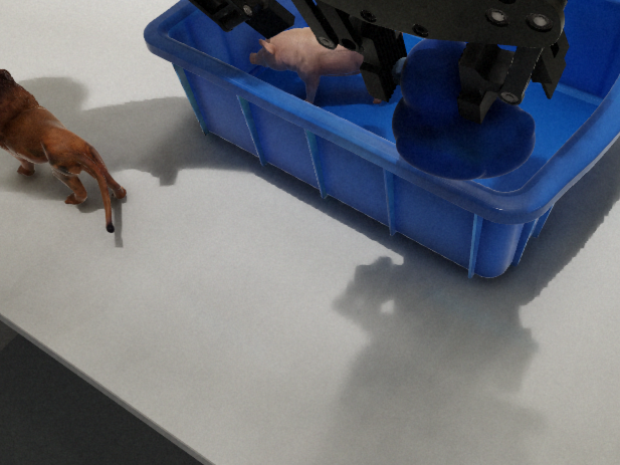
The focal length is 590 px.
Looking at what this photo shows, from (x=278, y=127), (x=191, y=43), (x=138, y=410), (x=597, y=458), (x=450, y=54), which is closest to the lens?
(x=450, y=54)

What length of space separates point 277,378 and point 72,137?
0.171 meters

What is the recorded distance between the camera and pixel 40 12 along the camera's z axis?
0.502 metres

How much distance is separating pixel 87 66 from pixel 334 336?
0.955 ft

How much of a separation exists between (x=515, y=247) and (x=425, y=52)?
13.4cm

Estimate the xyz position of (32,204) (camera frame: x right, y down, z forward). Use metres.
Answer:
(-0.164, -0.017, 0.370)

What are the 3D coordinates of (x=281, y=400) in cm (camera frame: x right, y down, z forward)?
(-1.2, 7.7, 27.5)

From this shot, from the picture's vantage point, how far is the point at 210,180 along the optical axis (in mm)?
365

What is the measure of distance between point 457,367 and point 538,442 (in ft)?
0.154

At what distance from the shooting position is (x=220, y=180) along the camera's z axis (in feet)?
1.195

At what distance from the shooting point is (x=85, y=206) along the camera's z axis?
1.195 ft

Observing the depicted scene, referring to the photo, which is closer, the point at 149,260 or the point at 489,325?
the point at 489,325

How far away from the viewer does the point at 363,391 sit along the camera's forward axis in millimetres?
272

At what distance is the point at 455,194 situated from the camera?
246mm

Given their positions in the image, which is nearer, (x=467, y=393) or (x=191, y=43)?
(x=467, y=393)

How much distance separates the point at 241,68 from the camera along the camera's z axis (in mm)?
404

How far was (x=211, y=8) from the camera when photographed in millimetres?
293
